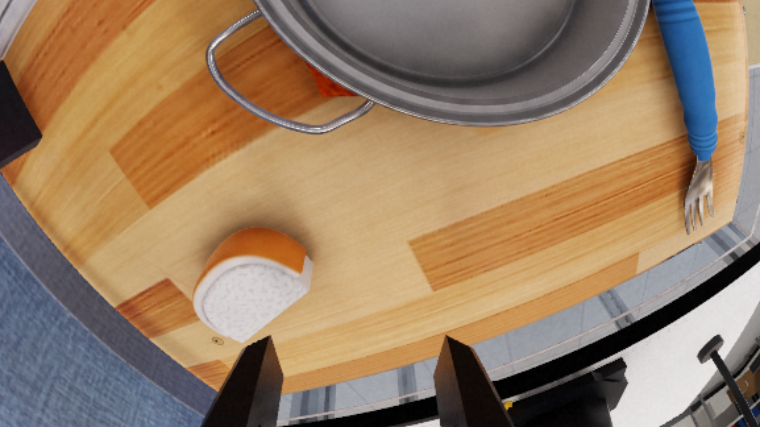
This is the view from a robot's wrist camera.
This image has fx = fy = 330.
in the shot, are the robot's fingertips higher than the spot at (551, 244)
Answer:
no
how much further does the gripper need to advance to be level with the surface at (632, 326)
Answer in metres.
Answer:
around 0.072 metres
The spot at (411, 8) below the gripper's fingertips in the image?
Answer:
no
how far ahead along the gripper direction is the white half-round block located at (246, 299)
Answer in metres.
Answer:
around 0.028 metres
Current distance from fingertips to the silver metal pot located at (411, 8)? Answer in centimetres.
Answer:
around 11.3 centimetres
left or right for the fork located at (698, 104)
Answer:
right
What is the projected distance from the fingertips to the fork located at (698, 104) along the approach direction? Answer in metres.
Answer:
around 0.031 metres
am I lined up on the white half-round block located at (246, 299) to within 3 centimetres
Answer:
no
